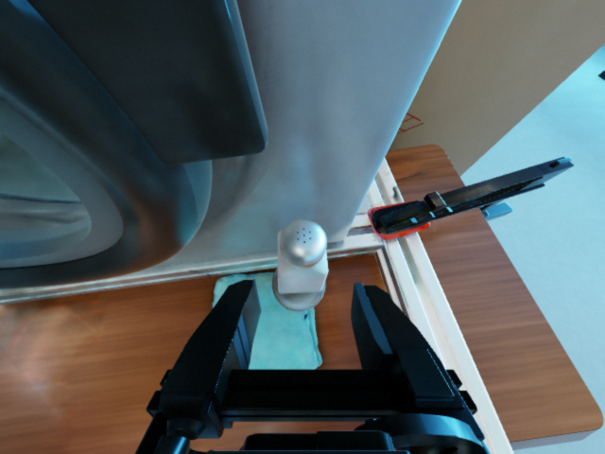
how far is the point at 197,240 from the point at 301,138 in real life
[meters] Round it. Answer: 0.12 m
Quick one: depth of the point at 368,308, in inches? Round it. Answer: 3 in
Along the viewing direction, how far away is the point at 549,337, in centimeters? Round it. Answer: 19 cm
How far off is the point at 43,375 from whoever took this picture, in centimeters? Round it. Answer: 19 cm
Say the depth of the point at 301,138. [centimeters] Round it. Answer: 7 cm
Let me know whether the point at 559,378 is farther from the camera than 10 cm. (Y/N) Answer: Y
